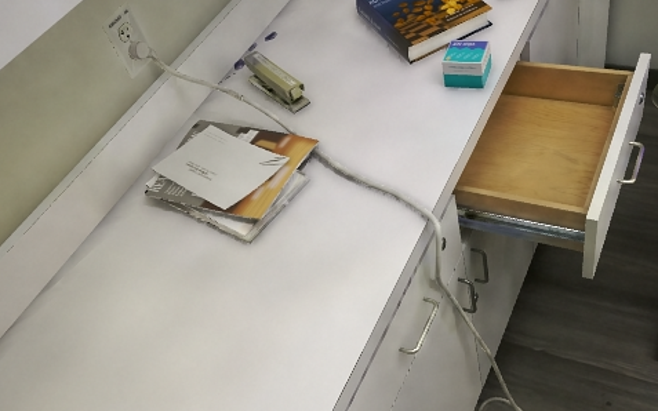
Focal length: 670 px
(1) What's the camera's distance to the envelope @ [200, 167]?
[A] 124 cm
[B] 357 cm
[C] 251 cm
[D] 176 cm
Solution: A
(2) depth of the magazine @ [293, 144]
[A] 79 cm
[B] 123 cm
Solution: B
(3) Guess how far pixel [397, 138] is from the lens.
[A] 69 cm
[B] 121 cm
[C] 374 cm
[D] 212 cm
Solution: B
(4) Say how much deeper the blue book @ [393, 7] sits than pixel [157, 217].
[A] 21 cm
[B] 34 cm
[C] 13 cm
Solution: A
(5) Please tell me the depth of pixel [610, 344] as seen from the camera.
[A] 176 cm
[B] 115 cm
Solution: A
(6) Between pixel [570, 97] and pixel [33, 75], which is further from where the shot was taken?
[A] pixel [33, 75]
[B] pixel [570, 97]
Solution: B
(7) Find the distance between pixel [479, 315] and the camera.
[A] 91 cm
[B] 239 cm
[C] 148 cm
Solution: C
